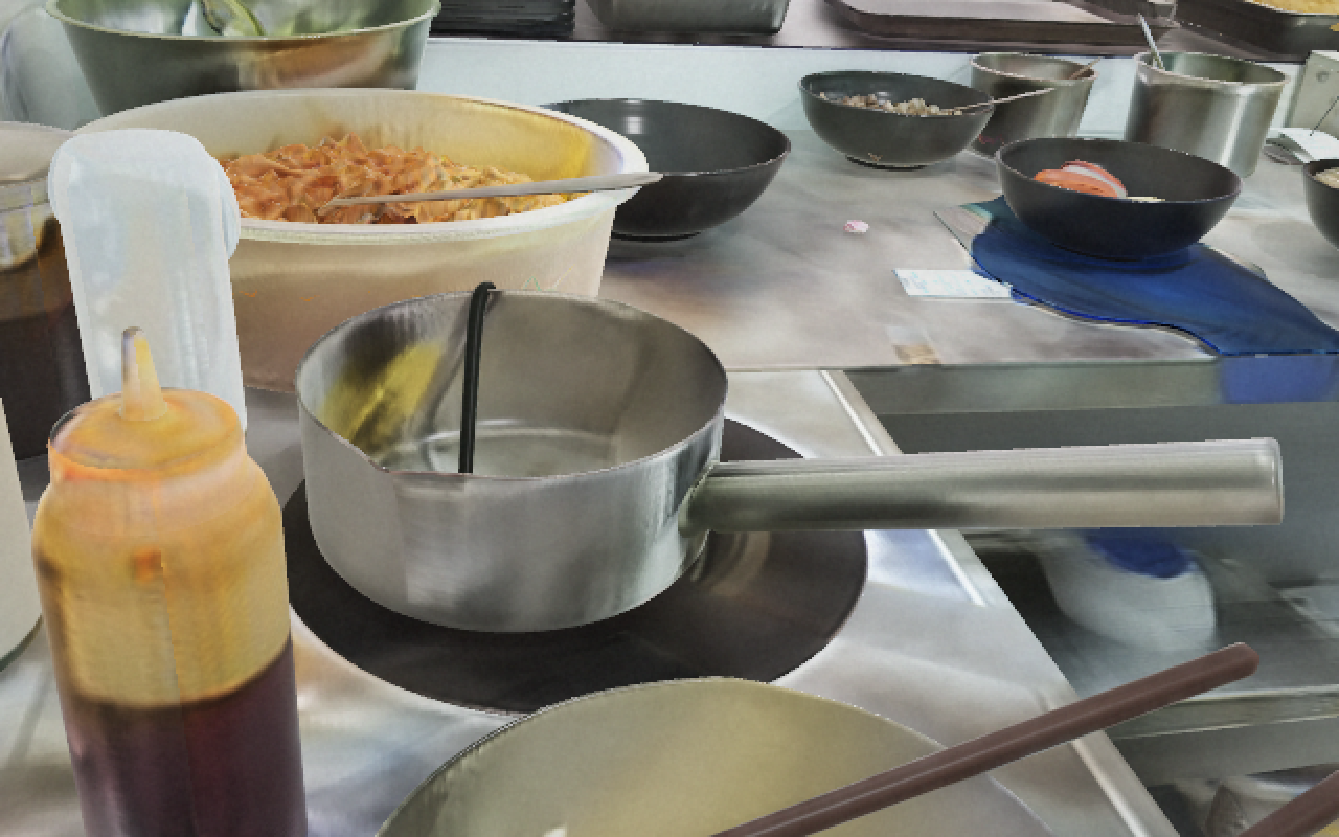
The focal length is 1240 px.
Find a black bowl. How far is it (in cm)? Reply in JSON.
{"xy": [1147, 231], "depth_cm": 96.7}
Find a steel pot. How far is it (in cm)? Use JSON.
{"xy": [578, 465], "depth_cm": 66.7}
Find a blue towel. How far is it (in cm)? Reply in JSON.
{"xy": [1049, 275], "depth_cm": 99.1}
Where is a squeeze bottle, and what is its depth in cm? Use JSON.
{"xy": [166, 628], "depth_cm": 34.3}
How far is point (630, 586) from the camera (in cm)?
53.7
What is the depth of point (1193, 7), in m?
1.61
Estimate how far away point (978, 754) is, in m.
0.35
